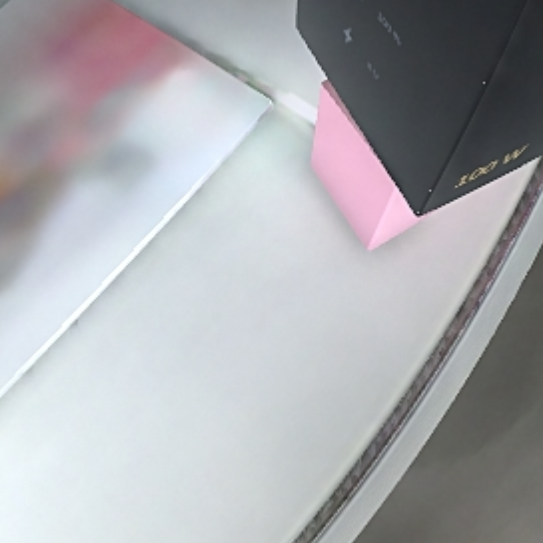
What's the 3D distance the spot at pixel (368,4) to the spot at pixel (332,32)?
2.8 cm
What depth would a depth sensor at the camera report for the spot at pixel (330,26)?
15.8 cm
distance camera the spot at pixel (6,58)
24.9 cm
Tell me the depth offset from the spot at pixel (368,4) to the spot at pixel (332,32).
2.7 cm
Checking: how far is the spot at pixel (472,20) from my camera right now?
10.0 cm
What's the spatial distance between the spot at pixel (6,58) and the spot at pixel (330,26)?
16.5 cm
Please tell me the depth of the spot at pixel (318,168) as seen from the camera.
23.2 cm
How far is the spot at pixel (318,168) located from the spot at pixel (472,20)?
13.4 cm
